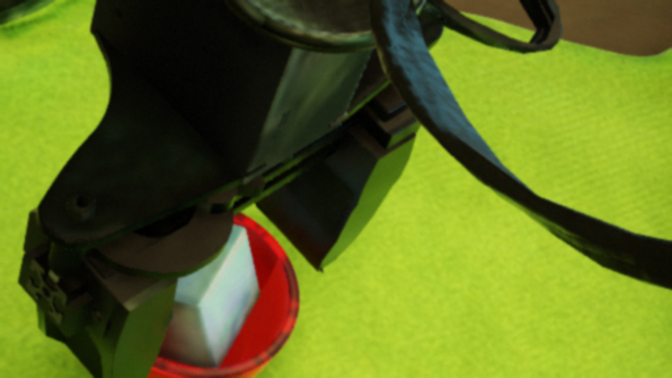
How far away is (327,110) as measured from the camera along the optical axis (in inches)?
11.98

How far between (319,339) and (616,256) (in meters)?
0.24

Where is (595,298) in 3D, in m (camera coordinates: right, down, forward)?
(0.068, 0.029, 0.422)

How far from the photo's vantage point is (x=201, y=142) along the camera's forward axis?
0.30 metres

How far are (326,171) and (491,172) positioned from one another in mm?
182

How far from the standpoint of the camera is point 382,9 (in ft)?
0.65

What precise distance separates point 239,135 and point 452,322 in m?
0.13

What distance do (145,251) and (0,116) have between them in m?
0.12

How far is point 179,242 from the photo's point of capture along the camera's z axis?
29.7 centimetres

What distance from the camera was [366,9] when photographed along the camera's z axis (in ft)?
0.88

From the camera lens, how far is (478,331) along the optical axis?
40.5cm

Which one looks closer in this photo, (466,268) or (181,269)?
(181,269)

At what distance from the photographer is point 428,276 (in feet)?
1.35

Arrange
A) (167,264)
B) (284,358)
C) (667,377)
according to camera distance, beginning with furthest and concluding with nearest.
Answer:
(667,377) → (284,358) → (167,264)

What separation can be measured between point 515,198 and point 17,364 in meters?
0.22

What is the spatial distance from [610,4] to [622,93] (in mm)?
39

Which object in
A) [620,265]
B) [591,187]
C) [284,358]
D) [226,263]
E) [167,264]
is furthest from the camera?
[591,187]

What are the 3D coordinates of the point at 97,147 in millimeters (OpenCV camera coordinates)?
(-43, -8, 294)

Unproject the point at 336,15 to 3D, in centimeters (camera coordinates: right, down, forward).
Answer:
(0.0, -2.9, 26.7)

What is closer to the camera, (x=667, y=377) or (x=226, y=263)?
(x=226, y=263)

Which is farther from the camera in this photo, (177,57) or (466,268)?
(466,268)

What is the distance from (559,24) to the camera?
0.29 metres

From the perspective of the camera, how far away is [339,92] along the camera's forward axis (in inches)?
11.88
